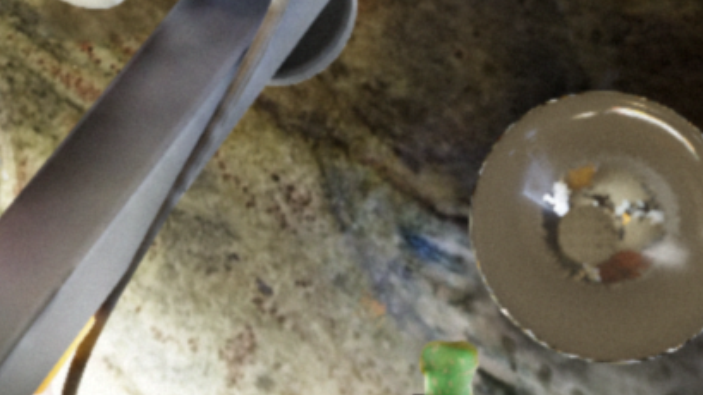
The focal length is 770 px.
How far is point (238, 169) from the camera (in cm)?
43.0
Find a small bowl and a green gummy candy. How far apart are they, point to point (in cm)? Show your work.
Small bowl: at (585, 263), depth ≈ 40.0 cm
Green gummy candy: at (447, 364), depth ≈ 17.4 cm
Offset across the image ≈ 8.3 cm
Depth offset = 40.0 − 17.4 = 22.6 cm
Straight-line distance = √(offset across the image² + depth offset²) = √(8.3² + 22.6²) = 24.1 cm
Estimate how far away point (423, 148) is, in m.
0.425
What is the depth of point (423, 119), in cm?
42.9
